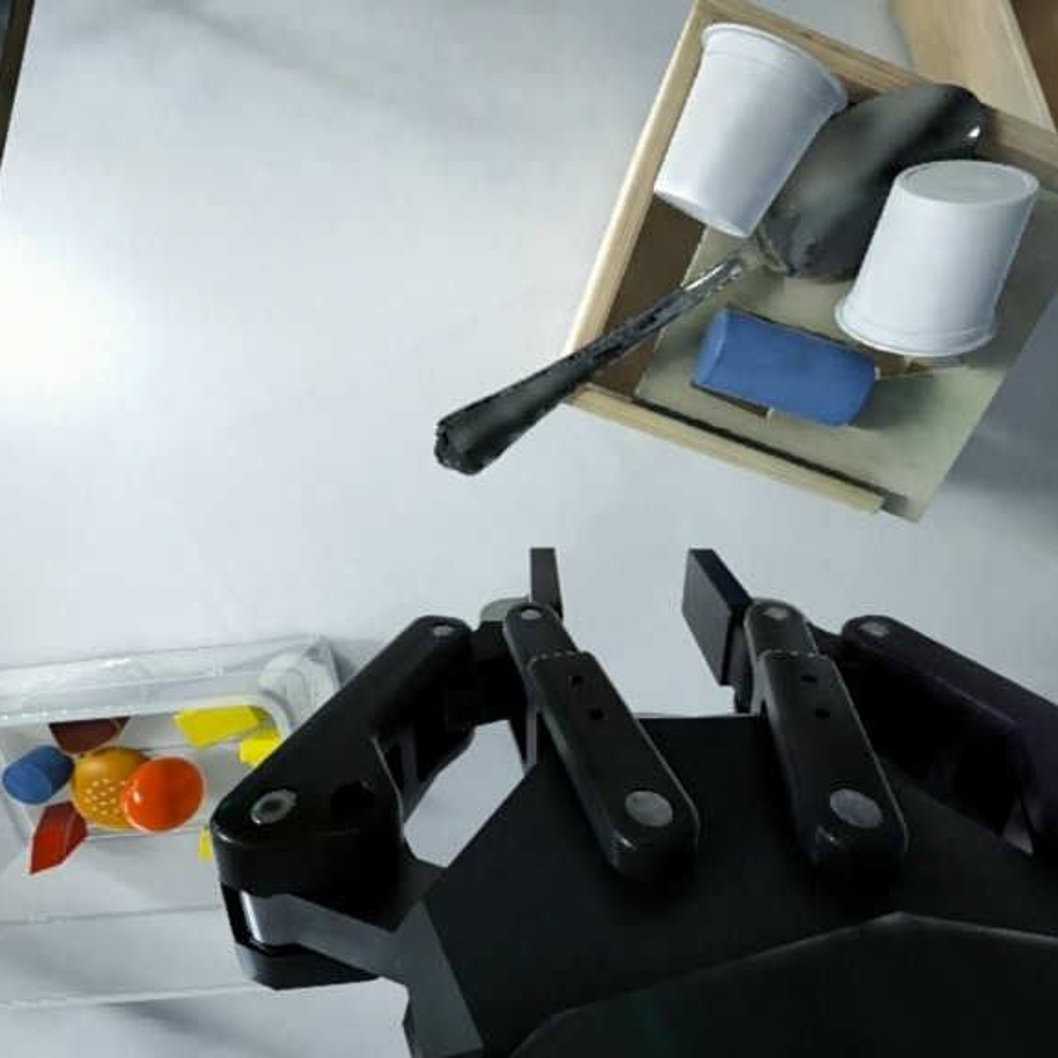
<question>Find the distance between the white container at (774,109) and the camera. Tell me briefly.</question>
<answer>0.173 metres from the camera.</answer>
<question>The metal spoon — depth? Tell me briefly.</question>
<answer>Somewhere near 0.216 metres.</answer>
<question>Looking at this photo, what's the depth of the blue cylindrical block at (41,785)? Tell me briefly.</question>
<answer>Close to 0.423 metres.</answer>
